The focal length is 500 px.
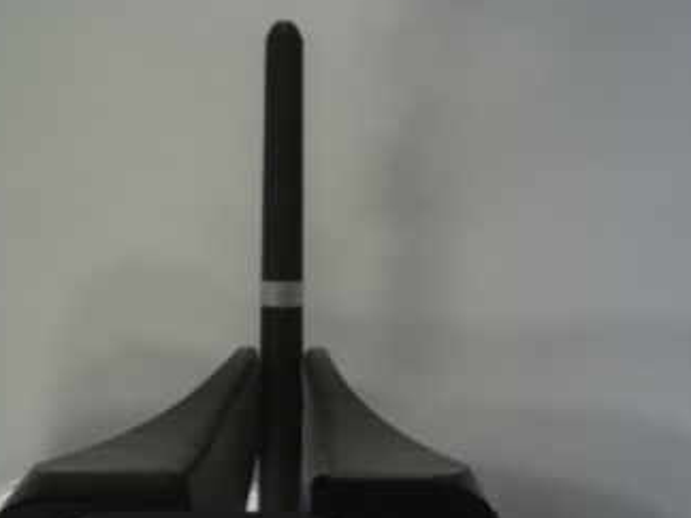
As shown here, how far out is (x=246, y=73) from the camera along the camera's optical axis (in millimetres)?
172

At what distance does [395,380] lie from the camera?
164mm

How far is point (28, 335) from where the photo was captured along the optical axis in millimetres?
180

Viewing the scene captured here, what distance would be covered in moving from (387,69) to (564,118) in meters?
0.056

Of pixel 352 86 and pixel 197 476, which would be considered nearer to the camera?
pixel 197 476

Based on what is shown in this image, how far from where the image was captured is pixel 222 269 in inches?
6.75

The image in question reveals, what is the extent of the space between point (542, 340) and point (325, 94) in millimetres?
105

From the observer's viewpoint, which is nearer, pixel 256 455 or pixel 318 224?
pixel 256 455

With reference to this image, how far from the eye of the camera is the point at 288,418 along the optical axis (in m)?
0.112

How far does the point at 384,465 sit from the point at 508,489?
0.118m

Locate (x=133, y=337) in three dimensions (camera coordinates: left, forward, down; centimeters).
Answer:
(7.7, 17.5, 2.9)

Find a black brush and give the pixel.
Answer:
[278, 305]

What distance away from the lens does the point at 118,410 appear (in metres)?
0.175

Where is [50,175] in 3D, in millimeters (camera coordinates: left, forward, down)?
(108, 180, -30)

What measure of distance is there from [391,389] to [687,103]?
0.396 feet

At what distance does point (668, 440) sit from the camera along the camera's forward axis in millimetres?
154

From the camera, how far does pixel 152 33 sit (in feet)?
0.578

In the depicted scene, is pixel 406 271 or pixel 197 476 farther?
pixel 406 271
